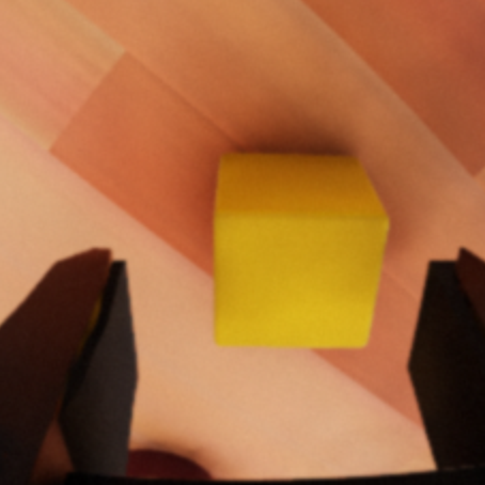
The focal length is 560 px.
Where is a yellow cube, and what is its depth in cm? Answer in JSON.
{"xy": [315, 231], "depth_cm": 9.3}
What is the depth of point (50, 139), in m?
0.116
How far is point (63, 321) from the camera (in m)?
0.066
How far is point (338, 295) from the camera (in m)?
0.099
